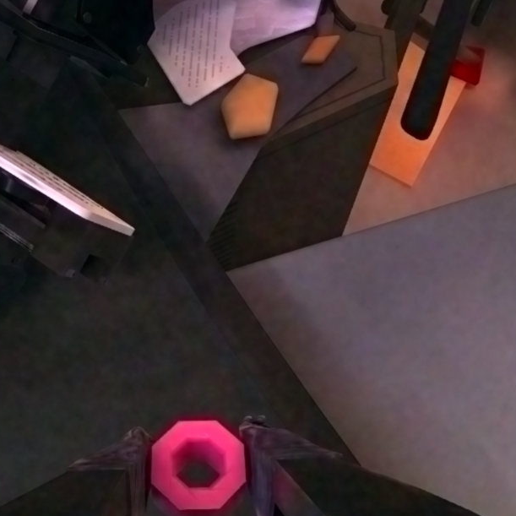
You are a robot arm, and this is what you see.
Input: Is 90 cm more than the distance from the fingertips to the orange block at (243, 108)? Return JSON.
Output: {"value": true}
